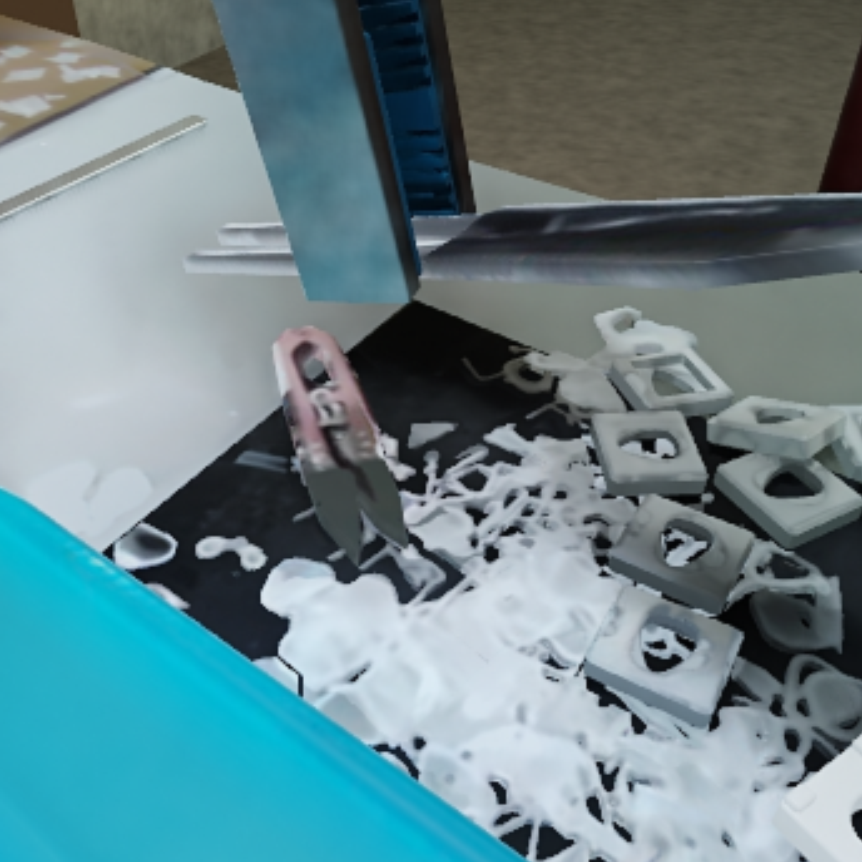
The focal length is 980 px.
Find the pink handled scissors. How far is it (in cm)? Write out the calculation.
Position in the image: (362, 469)
Opposite edges: (297, 455), (378, 428)
Apparent size = sqrt((378 - 297)^2 + (455 - 428)^2) = 85 px
True size: about 2.7 cm
Depth = focal length * true size / apparent size = 980 * 2.7 / 85 = 31.1 cm
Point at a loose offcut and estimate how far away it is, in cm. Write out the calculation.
Position in the image: (149, 552)
Opposite edges: (115, 546), (177, 546)
Apparent size = 177 - 115 = 62 px
True size: about 1.8 cm
Depth = focal length * true size / apparent size = 980 * 1.8 / 62 = 28.5 cm
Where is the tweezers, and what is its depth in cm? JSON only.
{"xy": [522, 239], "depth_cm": 18.1}
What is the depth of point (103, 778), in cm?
20.1
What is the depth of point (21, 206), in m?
0.441
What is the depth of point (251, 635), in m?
0.257
